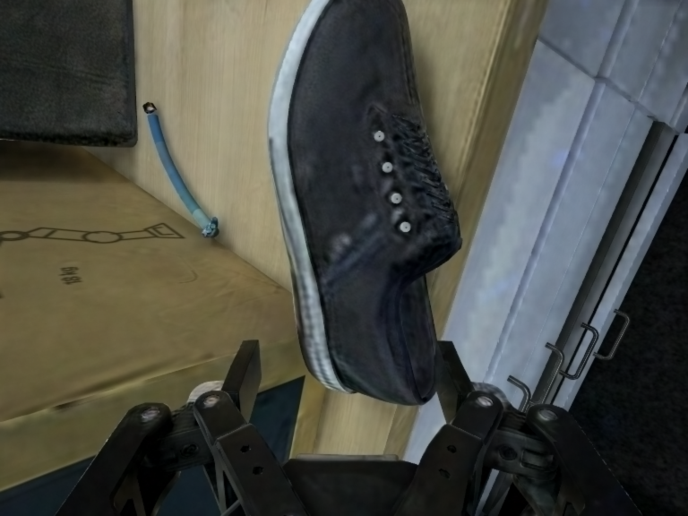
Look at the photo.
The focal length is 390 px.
What's the z-distance of the spot at pixel x=127, y=236 from the camera? Measure in m. Digits only.
0.390
If I drew a straight line from the sneaker seen at x=346, y=227 to the spot at pixel x=127, y=236, how long would it be? Measure in m. Digits only.
0.287
The spot at pixel x=424, y=233 vs the blue cord seen at x=157, y=133, which is nearer the lens?
spot at pixel x=424, y=233
How far off is the sneaker seen at x=346, y=227 from whoever took this picture? Measure in m. Digits only.
0.200
Who is nearer to the camera, the spot at pixel x=100, y=514 or the spot at pixel x=111, y=310?
spot at pixel x=100, y=514
how about the spot at pixel x=326, y=326, is it farther than 0.4 metres from the camera
no
